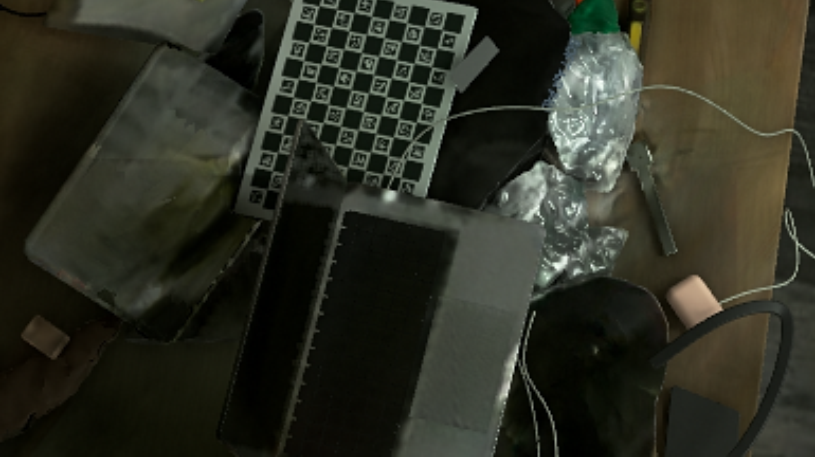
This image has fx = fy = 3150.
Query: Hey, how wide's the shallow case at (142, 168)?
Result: ~0.7 feet.
